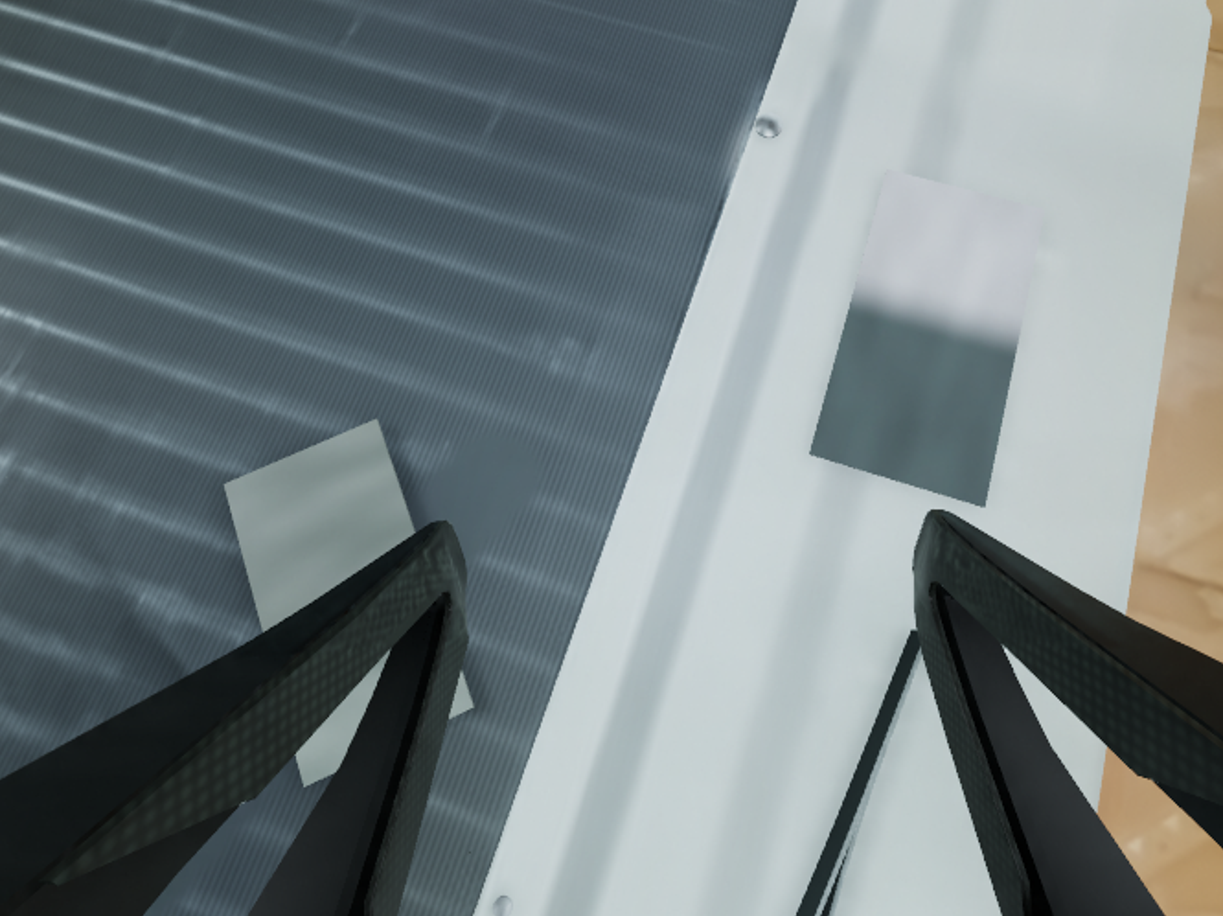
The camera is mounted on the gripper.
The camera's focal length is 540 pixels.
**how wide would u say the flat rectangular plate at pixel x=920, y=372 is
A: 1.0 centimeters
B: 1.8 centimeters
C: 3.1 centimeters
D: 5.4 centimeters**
D

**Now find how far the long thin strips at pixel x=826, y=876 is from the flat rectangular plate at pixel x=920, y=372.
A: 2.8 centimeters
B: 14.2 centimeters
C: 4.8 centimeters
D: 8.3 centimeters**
B

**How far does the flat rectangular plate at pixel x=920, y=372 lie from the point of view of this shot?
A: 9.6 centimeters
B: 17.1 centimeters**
B

